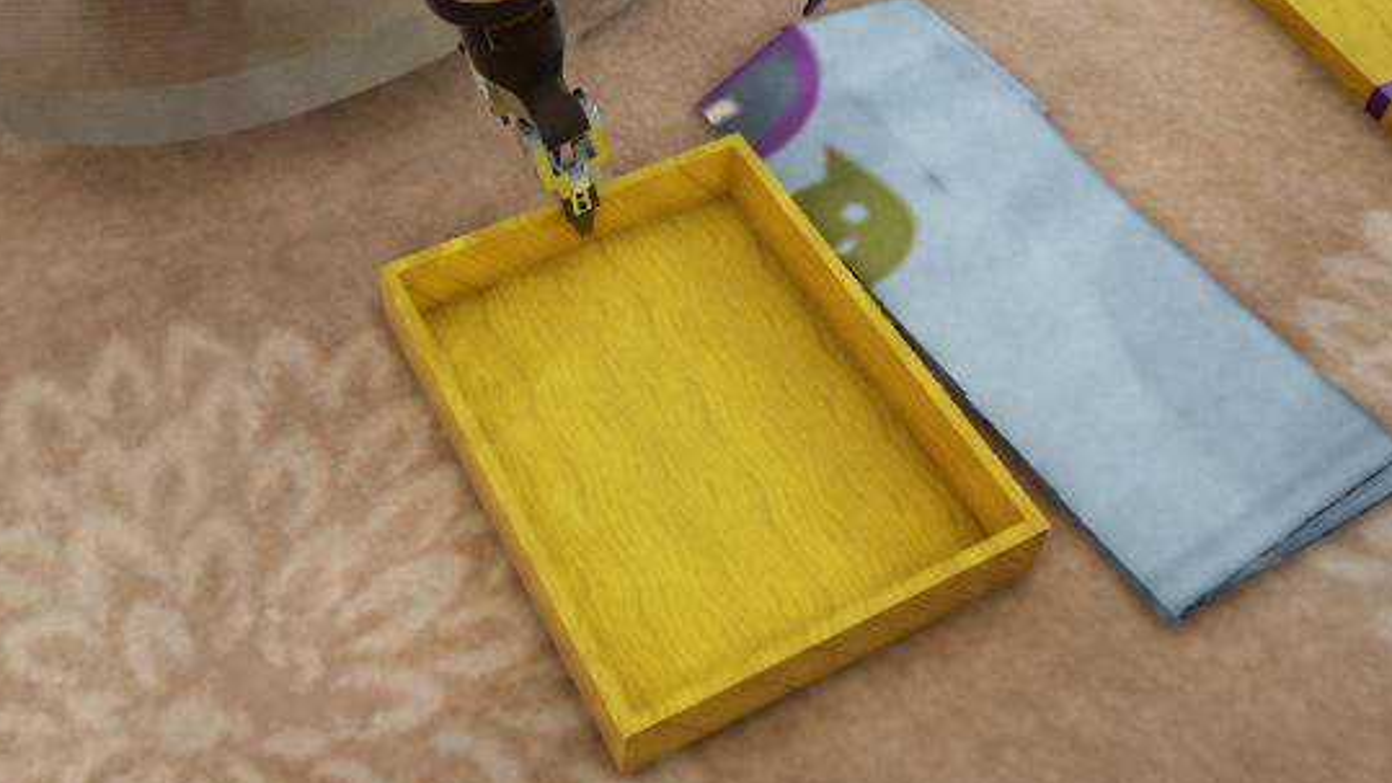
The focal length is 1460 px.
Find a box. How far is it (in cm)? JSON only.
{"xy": [600, 427], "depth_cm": 76.1}
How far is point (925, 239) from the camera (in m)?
0.83
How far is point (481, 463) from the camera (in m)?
0.70
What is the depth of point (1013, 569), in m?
0.70
